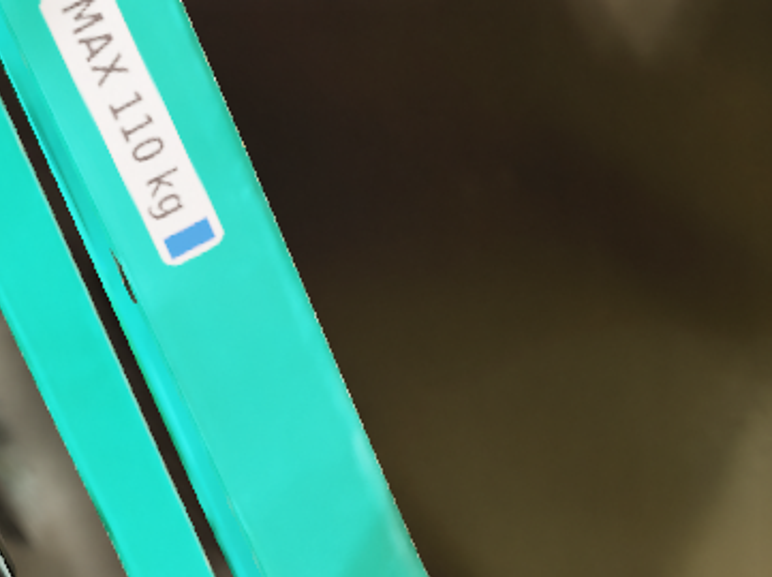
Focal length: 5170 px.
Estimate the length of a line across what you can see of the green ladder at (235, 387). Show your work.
Physical span ≈ 9.4 cm
Edge pixels: (162, 420), (328, 345)
Apparent span = √((328 - 162)² + (420 - 345)²) = 182 px
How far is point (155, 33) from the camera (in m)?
2.400
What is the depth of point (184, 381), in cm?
257.5
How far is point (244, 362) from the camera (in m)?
2.581
